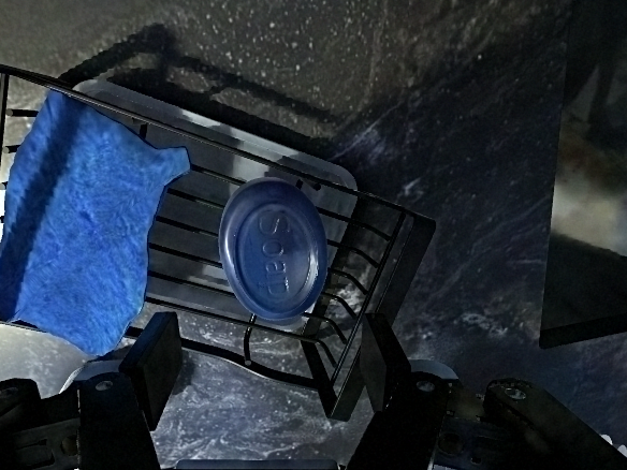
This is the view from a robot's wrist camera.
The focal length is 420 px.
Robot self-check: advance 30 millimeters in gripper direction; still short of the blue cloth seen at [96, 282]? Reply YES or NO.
YES
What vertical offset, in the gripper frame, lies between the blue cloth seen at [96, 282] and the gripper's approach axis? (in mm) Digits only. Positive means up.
+2
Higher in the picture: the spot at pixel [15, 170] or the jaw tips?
the spot at pixel [15, 170]
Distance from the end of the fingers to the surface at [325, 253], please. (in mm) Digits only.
72
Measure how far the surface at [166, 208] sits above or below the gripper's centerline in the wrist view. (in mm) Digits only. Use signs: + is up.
+22
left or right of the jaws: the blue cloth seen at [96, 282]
left
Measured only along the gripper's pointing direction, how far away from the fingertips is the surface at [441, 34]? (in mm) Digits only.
140
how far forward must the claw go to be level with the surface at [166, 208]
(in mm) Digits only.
112
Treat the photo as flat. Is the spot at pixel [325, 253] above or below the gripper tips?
above
